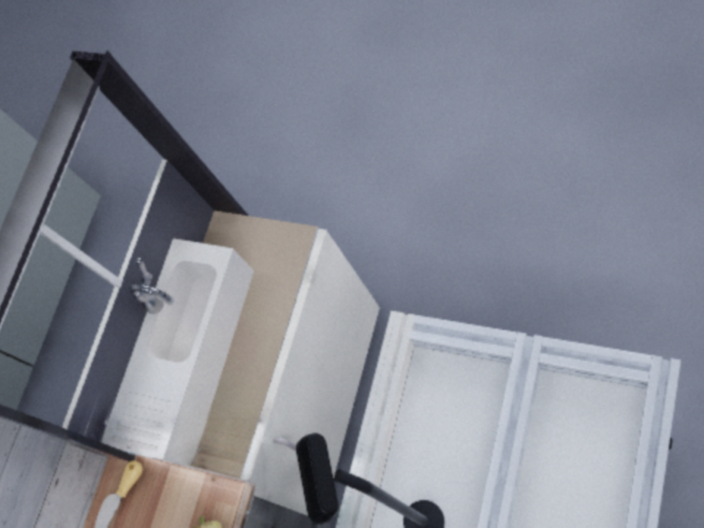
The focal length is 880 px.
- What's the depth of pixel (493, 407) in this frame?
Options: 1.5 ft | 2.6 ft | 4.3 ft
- 4.3 ft
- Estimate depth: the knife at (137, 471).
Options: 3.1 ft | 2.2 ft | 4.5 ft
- 4.5 ft
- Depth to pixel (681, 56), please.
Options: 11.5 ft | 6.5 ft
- 6.5 ft
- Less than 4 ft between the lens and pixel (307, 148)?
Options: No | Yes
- No
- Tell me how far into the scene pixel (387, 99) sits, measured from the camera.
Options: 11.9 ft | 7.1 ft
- 7.1 ft
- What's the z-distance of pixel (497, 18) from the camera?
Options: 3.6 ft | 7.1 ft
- 7.1 ft
